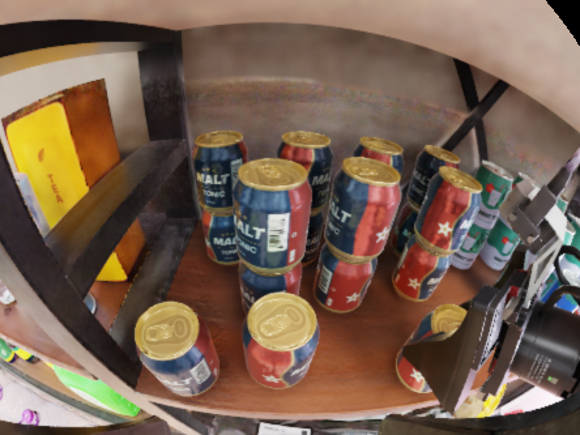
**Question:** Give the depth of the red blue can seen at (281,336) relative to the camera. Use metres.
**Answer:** 0.185 metres

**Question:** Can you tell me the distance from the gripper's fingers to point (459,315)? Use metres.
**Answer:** 0.211 metres

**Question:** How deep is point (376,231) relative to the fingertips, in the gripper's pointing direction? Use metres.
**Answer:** 0.144 metres

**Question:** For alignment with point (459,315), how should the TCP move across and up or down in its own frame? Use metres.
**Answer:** right 0.180 metres, down 0.024 metres

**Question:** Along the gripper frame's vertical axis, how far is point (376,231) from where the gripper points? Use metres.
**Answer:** up 0.048 metres

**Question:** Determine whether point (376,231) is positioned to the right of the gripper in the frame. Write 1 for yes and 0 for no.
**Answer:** 1

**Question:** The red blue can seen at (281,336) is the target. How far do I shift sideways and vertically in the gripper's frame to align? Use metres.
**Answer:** right 0.009 metres, down 0.025 metres

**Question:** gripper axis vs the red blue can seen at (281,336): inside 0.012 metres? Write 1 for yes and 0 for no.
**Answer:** 0

